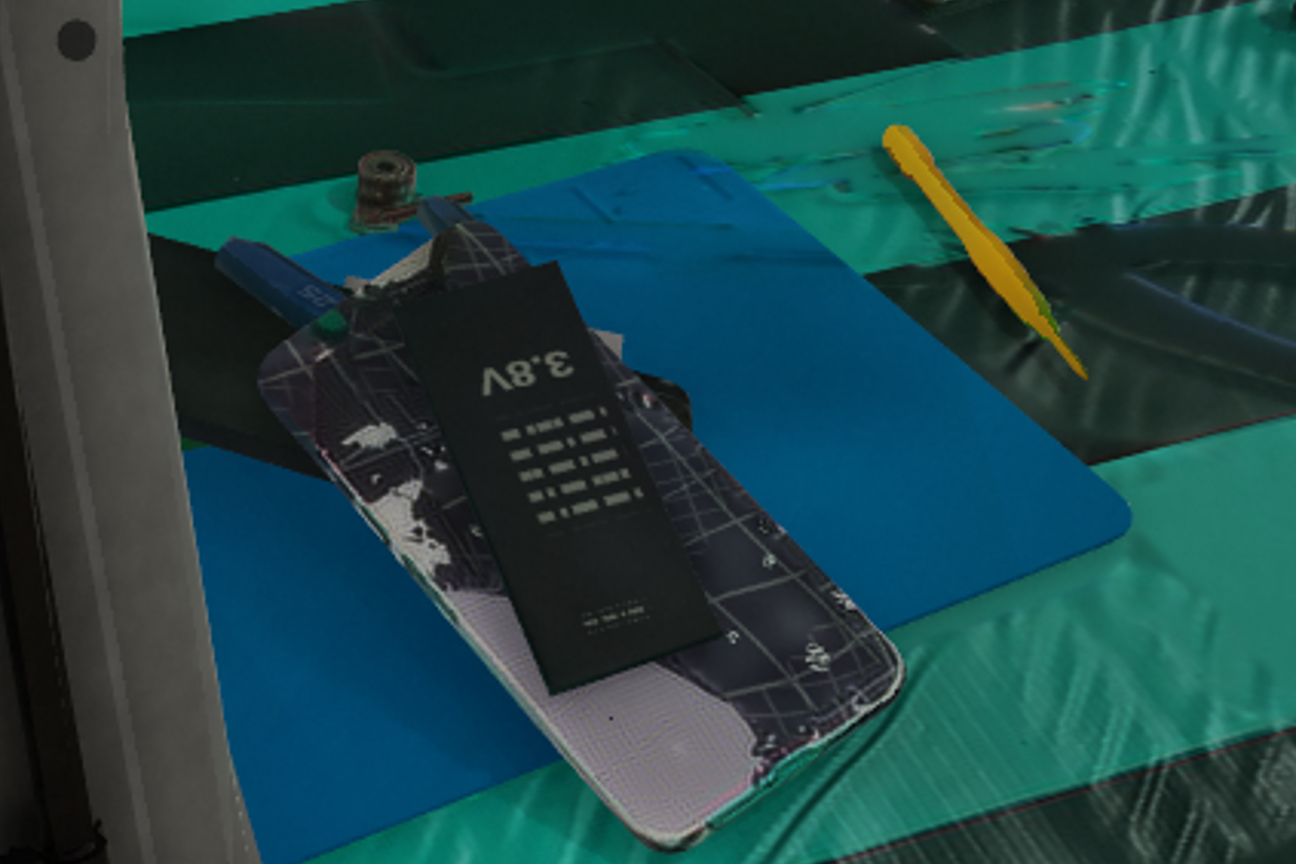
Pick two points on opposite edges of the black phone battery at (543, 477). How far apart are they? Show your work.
Actual size: about 4.2 cm
Edges: (472, 507), (634, 439)
Size in the image = sqrt((634 - 472)^2 + (507 - 439)^2) = 176 px
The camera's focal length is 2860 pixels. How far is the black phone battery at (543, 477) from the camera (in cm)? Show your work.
Distance = focal length * actual size / size in the image = 2860 * 4.2 / 176 = 68.2 cm
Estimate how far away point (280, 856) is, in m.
0.600
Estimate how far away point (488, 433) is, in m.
0.648
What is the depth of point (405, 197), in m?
0.788
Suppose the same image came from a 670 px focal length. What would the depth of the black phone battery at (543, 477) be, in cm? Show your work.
Distance = focal length * actual size / size in the image = 670 * 4.2 / 176 = 16.0 cm
